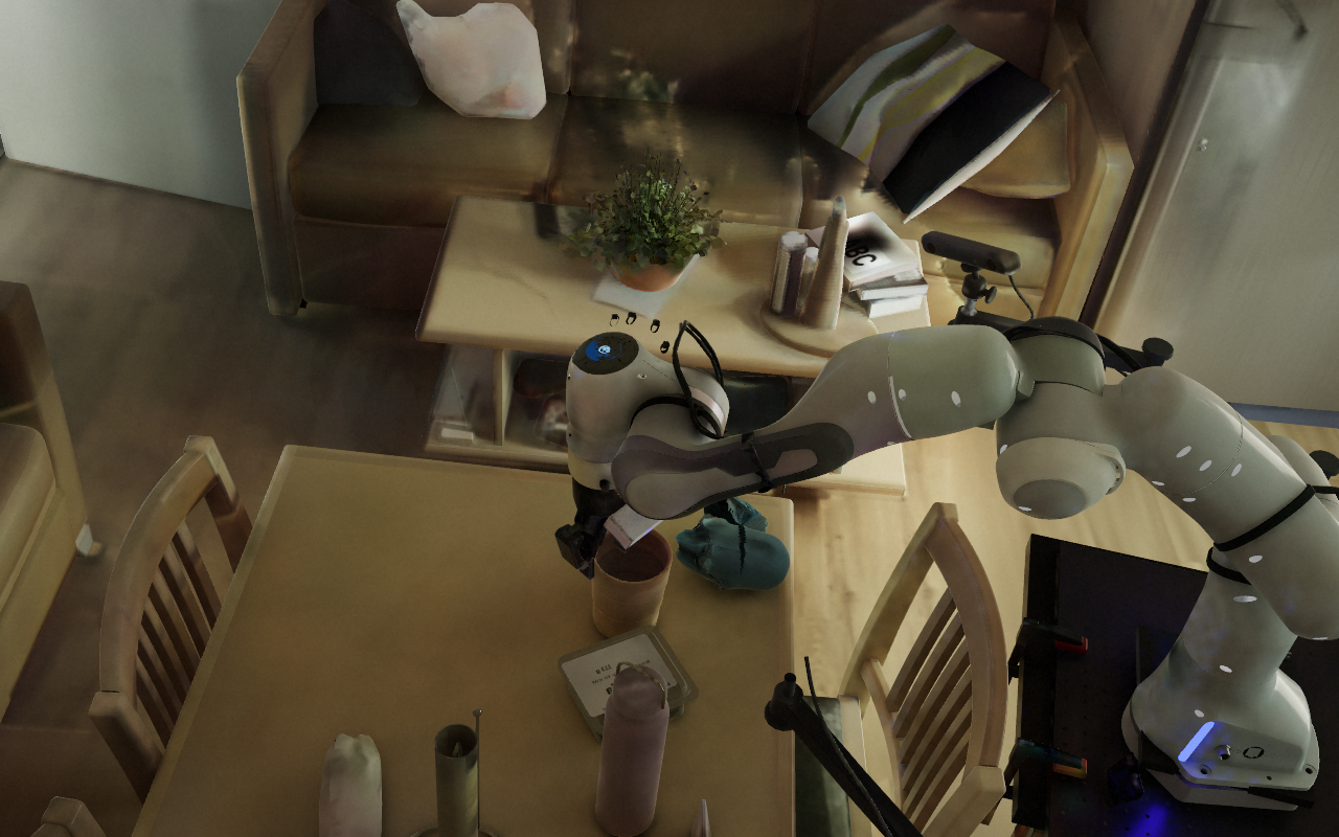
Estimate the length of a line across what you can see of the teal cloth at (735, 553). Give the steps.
Real size: about 13.7 cm
Edge pixels: (700, 518), (771, 588)
Size in the image = sqrt((771 - 700)^2 + (588 - 518)^2) = 100 px
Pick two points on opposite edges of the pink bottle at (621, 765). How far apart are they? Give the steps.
Real size: about 7.0 cm
Edge pixels: (599, 763), (661, 771)
Size in the image = sqrt((661 - 599)^2 + (771 - 763)^2) = 63 px
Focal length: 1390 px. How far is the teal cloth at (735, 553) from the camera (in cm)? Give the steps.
Depth = focal length * real size / size in the image = 1390 * 13.7 / 100 = 190.4 cm
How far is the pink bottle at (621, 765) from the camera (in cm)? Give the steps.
Depth = focal length * real size / size in the image = 1390 * 7.0 / 63 = 154.4 cm
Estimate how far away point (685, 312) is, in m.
2.905
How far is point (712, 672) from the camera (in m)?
1.821
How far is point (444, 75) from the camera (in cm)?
330.7
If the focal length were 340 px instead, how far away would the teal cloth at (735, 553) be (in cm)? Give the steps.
Depth = focal length * real size / size in the image = 340 * 13.7 / 100 = 46.6 cm
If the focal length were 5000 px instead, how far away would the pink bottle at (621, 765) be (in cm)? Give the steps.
Depth = focal length * real size / size in the image = 5000 * 7.0 / 63 = 555.6 cm
